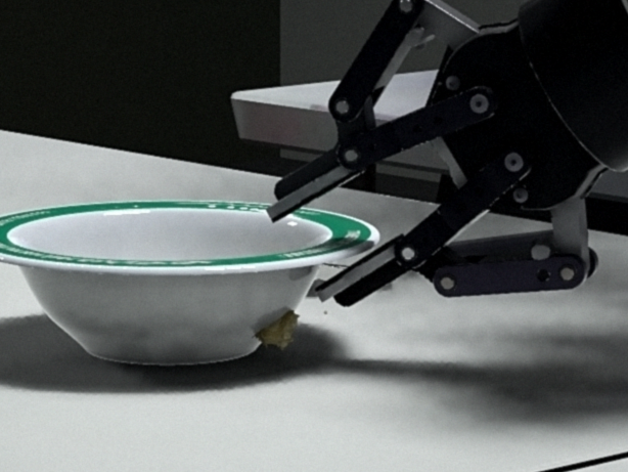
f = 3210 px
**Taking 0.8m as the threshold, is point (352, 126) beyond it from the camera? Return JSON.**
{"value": true}

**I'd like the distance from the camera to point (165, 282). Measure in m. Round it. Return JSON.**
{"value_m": 1.2}

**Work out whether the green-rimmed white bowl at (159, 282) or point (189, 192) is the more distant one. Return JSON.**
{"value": "point (189, 192)"}

